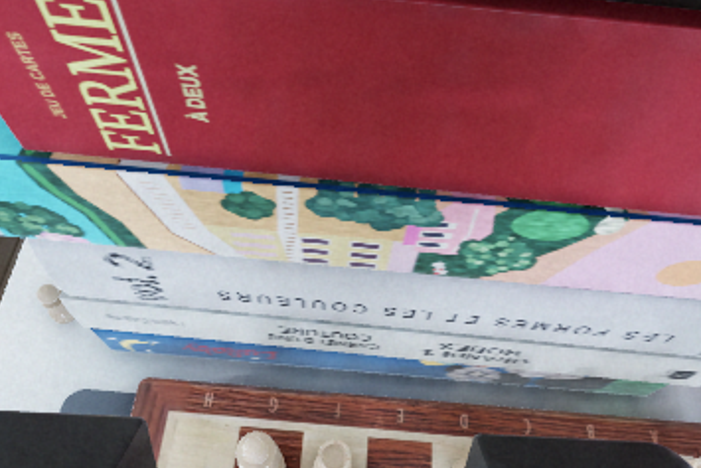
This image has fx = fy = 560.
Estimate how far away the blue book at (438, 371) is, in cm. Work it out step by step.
Real size ~ 29.3 cm
Edge pixels: (100, 338), (653, 392)
Size in the image = sqrt((653 - 100)**2 + (392 - 338)**2) = 556 px
Distance = focal length * real size / size in the image = 560 * 29.3 / 556 = 29.5 cm
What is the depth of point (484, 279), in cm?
21.1
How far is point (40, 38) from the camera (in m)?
0.13
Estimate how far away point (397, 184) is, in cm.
16.9
